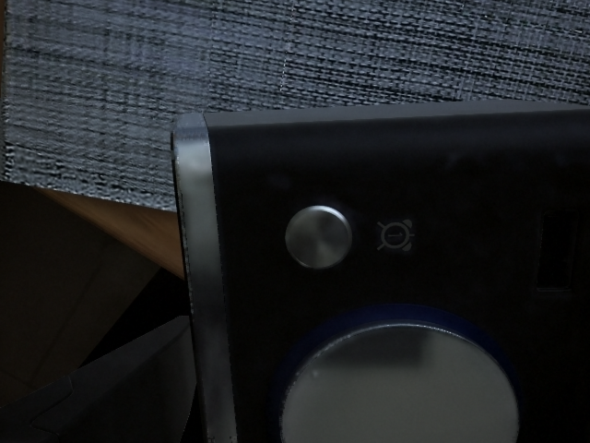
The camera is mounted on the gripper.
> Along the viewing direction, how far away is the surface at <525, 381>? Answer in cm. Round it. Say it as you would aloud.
eight centimetres
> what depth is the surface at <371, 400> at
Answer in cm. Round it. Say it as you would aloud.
eight centimetres
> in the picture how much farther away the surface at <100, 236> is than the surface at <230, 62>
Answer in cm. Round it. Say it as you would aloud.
seventy-one centimetres
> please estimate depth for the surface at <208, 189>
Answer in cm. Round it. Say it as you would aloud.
seven centimetres
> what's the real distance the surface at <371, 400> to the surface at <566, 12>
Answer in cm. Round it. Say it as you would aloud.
seventeen centimetres
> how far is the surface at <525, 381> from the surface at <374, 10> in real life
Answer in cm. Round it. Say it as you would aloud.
fifteen centimetres
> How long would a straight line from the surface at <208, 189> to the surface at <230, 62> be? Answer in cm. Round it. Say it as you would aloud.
thirteen centimetres
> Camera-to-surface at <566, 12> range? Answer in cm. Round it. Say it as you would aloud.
eighteen centimetres
